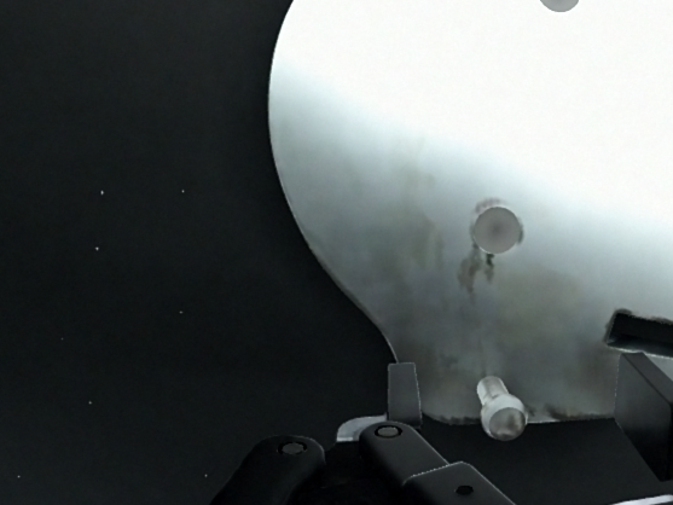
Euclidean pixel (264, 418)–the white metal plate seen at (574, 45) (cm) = 15
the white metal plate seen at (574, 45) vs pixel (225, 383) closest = white metal plate seen at (574, 45)
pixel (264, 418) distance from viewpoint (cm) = 20
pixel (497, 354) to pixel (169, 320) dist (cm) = 11
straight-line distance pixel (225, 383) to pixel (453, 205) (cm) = 10
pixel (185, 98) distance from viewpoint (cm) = 18
